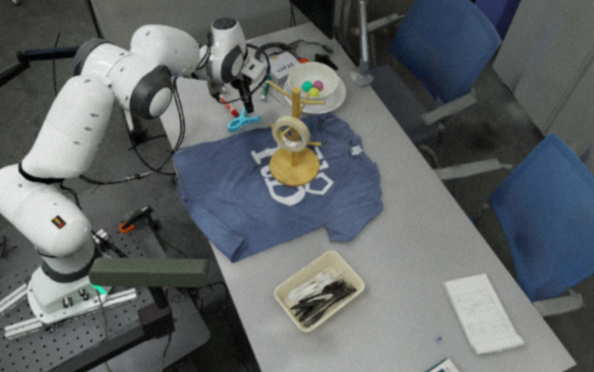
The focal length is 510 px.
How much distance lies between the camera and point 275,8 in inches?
104.97

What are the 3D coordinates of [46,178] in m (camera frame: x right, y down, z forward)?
(-0.513, -0.015, 1.034)

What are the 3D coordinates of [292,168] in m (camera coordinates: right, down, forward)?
(-0.014, -0.056, 1.643)

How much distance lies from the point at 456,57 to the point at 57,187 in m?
1.577

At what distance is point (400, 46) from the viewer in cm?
226.9

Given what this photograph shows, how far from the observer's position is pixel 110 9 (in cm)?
227.5

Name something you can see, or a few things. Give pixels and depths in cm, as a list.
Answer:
- beige tray [322,264]: 144.3 cm
- chair [561,214]: 157.5 cm
- wooden rack [295,162]: 163.4 cm
- white napkin [485,334]: 136.0 cm
- beige tape roll [302,133]: 144.8 cm

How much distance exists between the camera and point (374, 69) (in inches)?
92.61

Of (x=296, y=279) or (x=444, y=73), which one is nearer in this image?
(x=296, y=279)

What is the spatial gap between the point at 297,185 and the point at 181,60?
2.025 ft

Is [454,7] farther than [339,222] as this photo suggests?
Yes

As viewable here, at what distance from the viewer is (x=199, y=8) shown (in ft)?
8.095

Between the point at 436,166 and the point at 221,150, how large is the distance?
1.123 m

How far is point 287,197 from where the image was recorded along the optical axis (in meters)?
1.594

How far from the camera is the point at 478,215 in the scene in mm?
1884

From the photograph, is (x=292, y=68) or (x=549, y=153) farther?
(x=292, y=68)

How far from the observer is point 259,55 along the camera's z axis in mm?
1951

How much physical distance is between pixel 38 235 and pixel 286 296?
671mm
